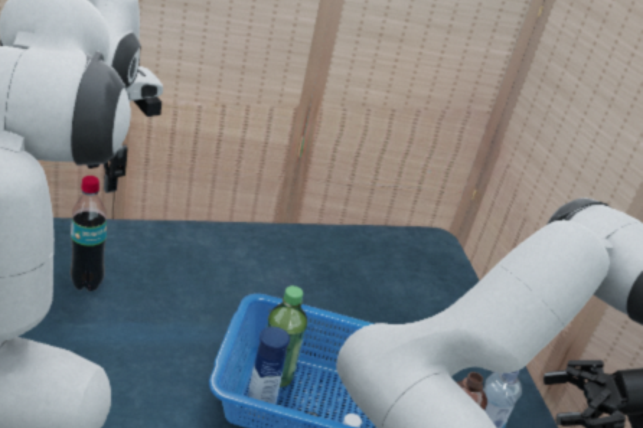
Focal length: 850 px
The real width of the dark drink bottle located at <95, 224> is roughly 0.06 meters.
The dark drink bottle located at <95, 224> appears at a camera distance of 1.52 meters.
